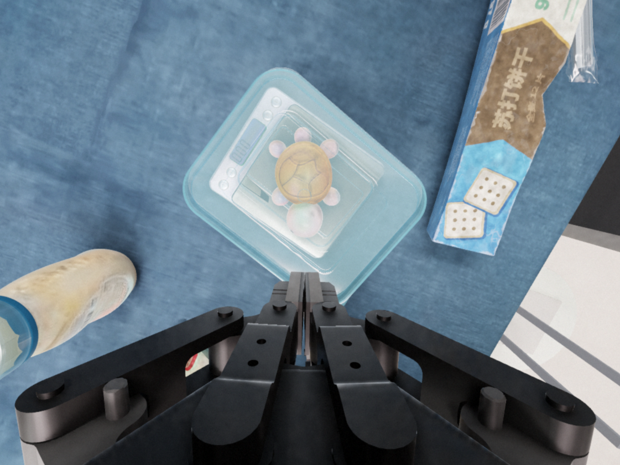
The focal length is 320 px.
Estimate how far from the lens the cracker box at <476, 178> is.
=> The cracker box at <476, 178> sits about 24.4 cm away.
Depth of the bottle at <89, 294> from the viewer?
=> Around 23.3 cm.
How far are pixel <519, 210> and pixel <38, 324> from each other?
=> About 38.4 cm.
Estimate, in the real 3D scene, the distance from the cracker box at <476, 178> to the bottle at <89, 294>.
=> About 30.3 cm, straight-line.
